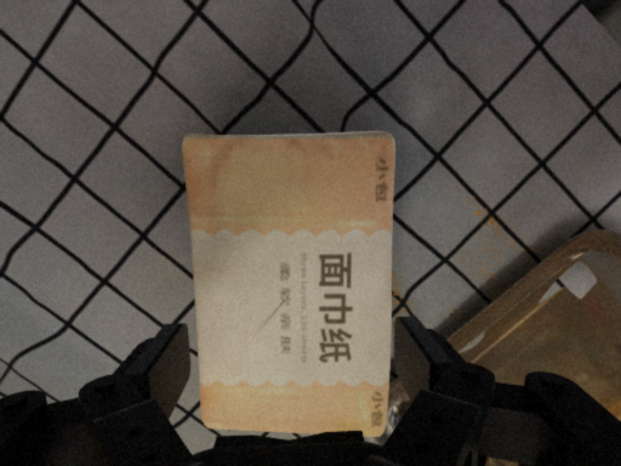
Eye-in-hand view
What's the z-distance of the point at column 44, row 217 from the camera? About 9.0 in
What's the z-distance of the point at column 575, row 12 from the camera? About 8.2 in
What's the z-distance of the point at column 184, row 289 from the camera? About 9.5 in
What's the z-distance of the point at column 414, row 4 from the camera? About 8.1 in
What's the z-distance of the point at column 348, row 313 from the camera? About 7.0 in
